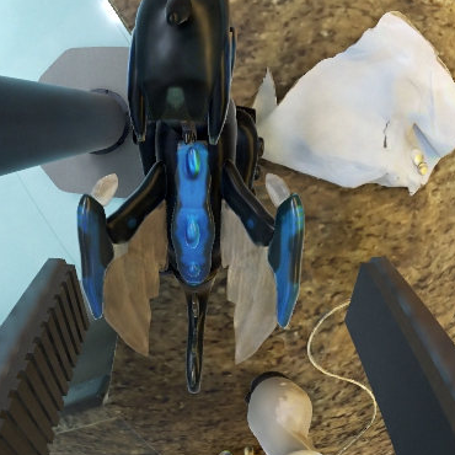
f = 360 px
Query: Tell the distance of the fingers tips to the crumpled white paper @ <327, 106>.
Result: 8.9 inches
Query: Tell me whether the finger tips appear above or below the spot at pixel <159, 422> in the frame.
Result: above
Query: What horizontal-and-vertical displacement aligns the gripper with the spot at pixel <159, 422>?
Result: left by 2.2 inches, down by 13.1 inches
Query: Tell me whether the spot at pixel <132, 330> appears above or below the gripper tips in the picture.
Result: below
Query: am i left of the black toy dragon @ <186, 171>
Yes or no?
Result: no
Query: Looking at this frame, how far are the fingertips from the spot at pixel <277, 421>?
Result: 9.7 inches
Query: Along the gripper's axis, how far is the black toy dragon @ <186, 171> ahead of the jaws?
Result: 4.3 inches
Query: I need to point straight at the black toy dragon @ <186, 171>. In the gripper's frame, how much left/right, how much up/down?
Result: left by 0.5 inches, down by 0.6 inches
